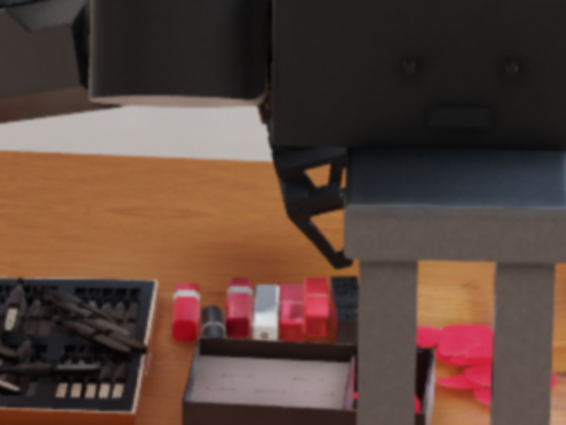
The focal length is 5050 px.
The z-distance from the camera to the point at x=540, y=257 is 3.44 metres.
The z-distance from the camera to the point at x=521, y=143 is 3.51 metres.
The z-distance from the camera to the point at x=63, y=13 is 3.63 metres.
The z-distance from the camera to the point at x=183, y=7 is 3.49 metres.
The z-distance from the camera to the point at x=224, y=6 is 3.50 metres.
